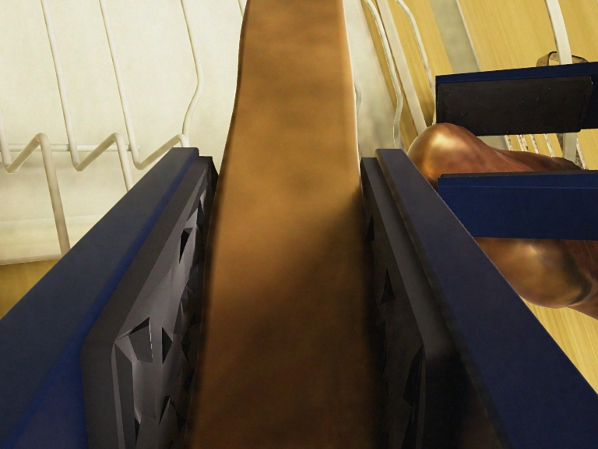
Along the viewing direction, how far away is the white dish rack located at (39, 142)?
(A) 0.409m
(B) 0.769m
(C) 0.217m
Answer:
C
How far is the white dish rack located at (39, 142) away from the spot at (304, 320)?
(A) 0.073m
(B) 0.180m
(C) 0.115m
(D) 0.283m
Answer:
B
Calculate the distance from the spot at (402, 72) to the spot at (334, 256).
(A) 0.219m
(B) 0.770m
(C) 0.411m
(D) 0.117m
Answer:
C
